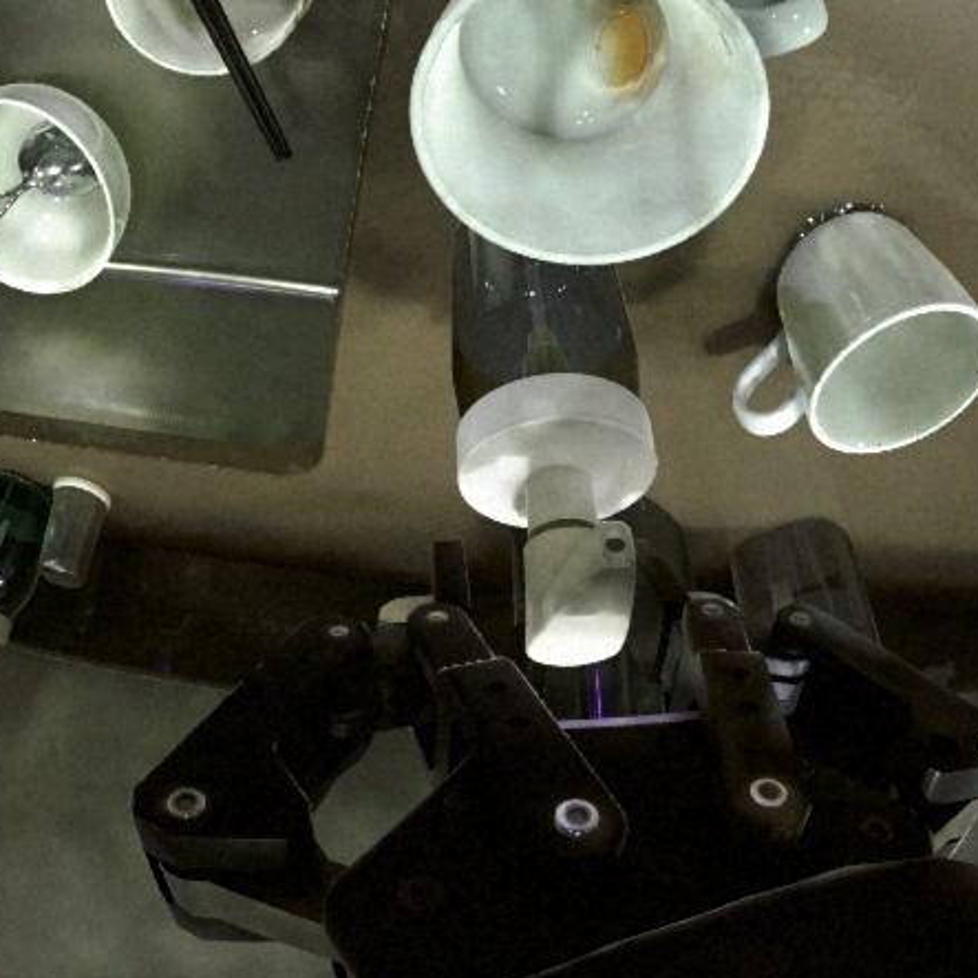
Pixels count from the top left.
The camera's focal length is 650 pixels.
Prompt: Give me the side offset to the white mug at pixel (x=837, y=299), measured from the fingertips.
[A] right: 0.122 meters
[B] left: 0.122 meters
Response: [A]

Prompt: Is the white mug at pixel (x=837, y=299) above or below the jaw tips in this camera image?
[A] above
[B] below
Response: [A]

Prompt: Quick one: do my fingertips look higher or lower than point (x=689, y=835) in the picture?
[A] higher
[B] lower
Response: [A]

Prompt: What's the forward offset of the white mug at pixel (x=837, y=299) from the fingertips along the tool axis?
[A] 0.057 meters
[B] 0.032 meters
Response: [A]

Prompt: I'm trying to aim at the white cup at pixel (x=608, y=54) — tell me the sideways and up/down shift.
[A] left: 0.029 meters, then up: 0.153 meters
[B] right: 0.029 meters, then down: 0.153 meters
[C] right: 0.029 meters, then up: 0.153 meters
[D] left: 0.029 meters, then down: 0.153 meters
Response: [C]

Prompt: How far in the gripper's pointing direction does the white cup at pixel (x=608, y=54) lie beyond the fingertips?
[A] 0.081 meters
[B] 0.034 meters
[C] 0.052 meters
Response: [C]

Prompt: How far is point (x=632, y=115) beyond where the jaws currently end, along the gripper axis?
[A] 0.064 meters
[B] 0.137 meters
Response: [A]

